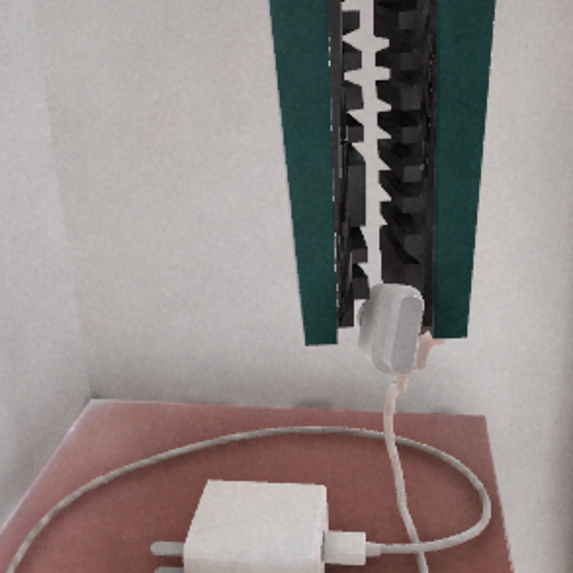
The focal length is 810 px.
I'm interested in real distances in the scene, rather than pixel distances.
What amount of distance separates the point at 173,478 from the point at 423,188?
0.328m

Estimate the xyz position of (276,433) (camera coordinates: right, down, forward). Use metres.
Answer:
(-0.005, 0.078, 0.431)

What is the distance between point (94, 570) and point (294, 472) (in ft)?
0.360

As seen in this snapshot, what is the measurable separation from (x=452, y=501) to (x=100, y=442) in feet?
0.606

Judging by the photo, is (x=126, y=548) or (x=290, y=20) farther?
(x=126, y=548)

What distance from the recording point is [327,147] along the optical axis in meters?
0.095

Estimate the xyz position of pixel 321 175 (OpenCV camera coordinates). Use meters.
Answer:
(0.004, -0.013, 0.096)

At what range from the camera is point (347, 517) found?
1.204ft

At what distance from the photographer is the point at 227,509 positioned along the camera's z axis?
1.079ft

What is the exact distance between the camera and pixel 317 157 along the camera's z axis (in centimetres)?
9.5

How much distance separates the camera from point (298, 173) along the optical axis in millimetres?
96

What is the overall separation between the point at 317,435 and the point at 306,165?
0.349 m

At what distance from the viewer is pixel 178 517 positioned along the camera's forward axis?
370mm

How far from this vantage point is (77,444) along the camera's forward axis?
0.429 metres

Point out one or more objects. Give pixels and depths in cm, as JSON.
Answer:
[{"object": "white charger plug", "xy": [255, 519], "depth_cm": 32.2}, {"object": "charging cable small plug", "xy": [384, 313], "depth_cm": 9.3}, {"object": "white charging cable plug", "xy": [356, 554], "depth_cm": 31.9}]

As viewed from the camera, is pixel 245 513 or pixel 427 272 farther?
pixel 245 513

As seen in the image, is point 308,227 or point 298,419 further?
point 298,419

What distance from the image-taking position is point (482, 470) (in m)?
0.398
